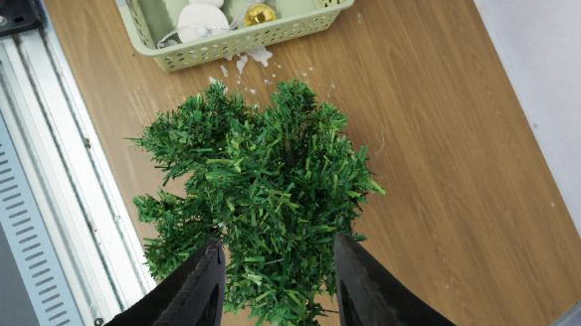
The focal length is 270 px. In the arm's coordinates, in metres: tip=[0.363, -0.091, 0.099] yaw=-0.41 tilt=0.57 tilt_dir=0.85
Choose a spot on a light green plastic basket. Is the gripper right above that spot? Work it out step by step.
Light green plastic basket: at (306, 9)
Spot straight below the gripper: (261, 226)
Offset right in the picture ≈ 0.100 m
Offset up in the picture ≈ 0.303 m
Picture right, in the arm's axes = (cos(yaw), sin(yaw)) = (cos(-0.41), sin(-0.41)) = (0.917, -0.399)
Picture up, in the arm's axes = (-sin(yaw), cos(yaw)) = (0.399, 0.917)
Move = offset right * picture right + offset up * picture up = 0.100 * (0.917, -0.399) + 0.303 * (0.399, 0.917) = (0.213, 0.238) m
Goal = tip + move = (0.363, -0.091) + (0.213, 0.238) = (0.576, 0.147) m
Distance to move = sqrt(0.213^2 + 0.238^2) = 0.319 m
Lined up (within 0.02 m)? 0.319 >= 0.02, so no
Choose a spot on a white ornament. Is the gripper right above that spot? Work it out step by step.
White ornament: at (209, 9)
Spot straight below the gripper: (261, 226)
Offset right in the picture ≈ -0.051 m
Offset up in the picture ≈ 0.260 m
Picture right, in the arm's axes = (cos(yaw), sin(yaw)) = (cos(-0.41), sin(-0.41)) = (0.917, -0.399)
Picture up, in the arm's axes = (-sin(yaw), cos(yaw)) = (0.399, 0.917)
Move = offset right * picture right + offset up * picture up = -0.051 * (0.917, -0.399) + 0.260 * (0.399, 0.917) = (0.057, 0.259) m
Goal = tip + move = (0.363, -0.091) + (0.057, 0.259) = (0.420, 0.168) m
Distance to move = sqrt(0.057^2 + 0.259^2) = 0.265 m
Lined up (within 0.02 m)? 0.265 >= 0.02, so no
